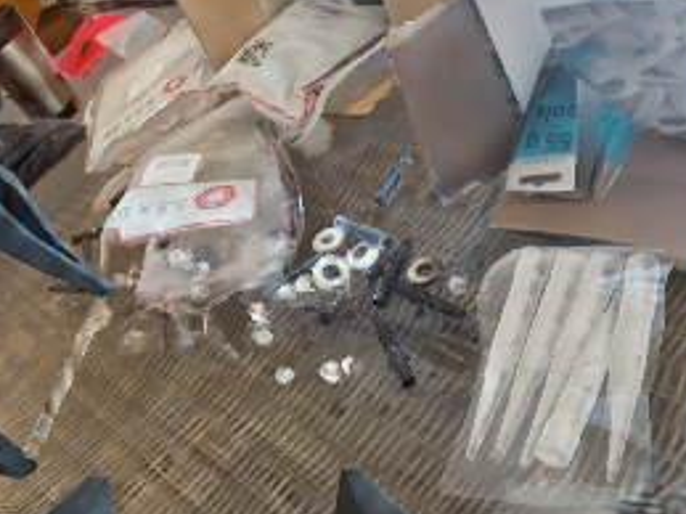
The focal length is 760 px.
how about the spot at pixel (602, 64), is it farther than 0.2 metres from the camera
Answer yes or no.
yes

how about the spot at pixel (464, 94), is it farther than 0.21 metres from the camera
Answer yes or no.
yes

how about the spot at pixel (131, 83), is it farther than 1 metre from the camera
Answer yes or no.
no

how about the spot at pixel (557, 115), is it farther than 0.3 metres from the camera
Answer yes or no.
yes

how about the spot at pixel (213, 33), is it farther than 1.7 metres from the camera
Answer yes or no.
no

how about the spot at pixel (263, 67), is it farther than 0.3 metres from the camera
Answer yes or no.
yes

